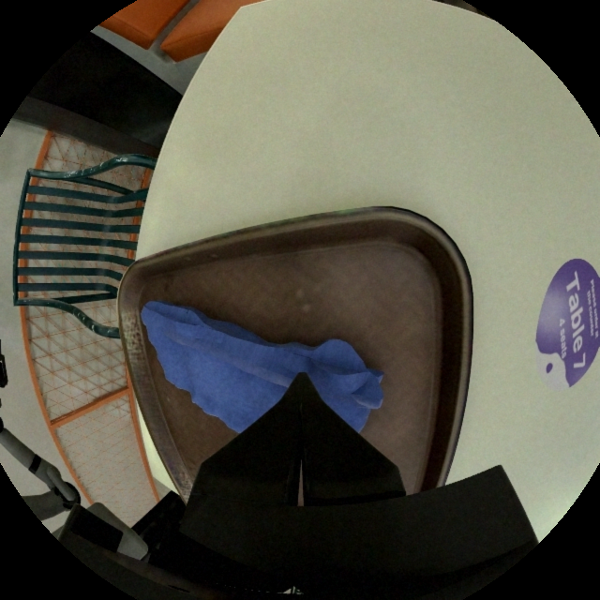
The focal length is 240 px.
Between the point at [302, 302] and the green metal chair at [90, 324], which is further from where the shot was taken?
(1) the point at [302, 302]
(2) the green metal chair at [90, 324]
(2)
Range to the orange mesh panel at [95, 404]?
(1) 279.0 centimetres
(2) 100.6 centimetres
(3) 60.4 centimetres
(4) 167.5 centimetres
(2)
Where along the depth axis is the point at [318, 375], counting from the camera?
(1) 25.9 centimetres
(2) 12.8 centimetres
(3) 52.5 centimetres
(2)
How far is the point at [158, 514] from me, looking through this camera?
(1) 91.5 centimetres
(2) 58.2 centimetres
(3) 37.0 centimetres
(3)
